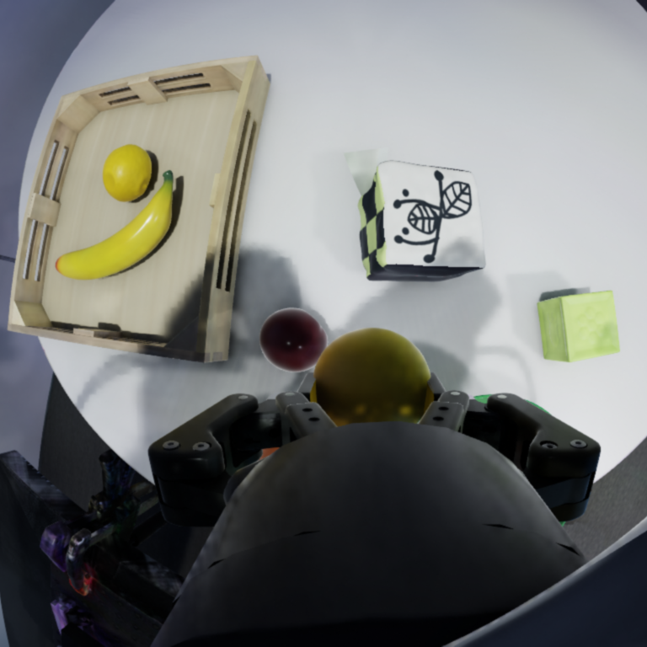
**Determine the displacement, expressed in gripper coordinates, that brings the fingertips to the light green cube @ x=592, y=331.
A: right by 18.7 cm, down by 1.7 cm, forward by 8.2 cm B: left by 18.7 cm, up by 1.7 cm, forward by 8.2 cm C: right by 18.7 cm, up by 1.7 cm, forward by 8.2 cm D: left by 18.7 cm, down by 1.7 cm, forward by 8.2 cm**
C

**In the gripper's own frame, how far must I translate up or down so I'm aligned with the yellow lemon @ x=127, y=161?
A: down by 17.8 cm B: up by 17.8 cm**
B

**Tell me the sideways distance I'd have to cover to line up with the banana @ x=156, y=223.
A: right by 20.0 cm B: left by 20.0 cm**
B

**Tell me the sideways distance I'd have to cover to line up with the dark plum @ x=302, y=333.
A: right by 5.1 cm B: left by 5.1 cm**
B

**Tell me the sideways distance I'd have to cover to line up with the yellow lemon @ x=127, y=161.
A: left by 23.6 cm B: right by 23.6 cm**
A

